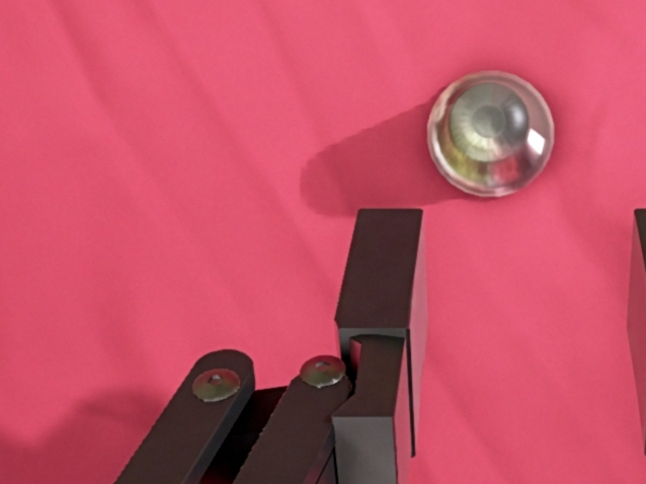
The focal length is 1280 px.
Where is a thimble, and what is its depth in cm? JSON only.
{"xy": [467, 139], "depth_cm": 18.3}
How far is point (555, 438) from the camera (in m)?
0.196
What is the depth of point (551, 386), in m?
0.197
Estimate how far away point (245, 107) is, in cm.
20.2
